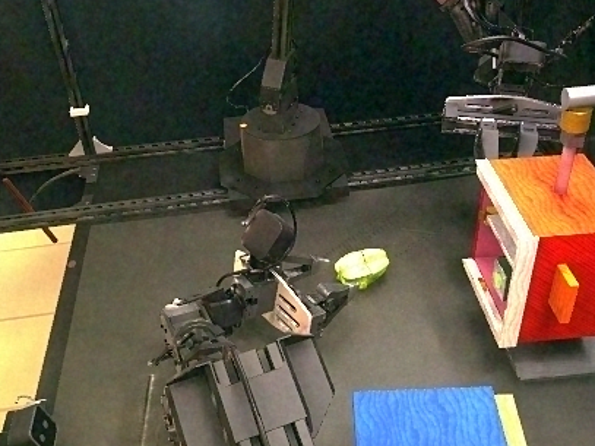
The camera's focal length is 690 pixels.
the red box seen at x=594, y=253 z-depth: 662 millimeters
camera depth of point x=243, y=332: 863 millimeters
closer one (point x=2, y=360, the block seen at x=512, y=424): The block seen at x=512, y=424
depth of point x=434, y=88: 1237 millimeters
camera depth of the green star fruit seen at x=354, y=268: 892 millimeters
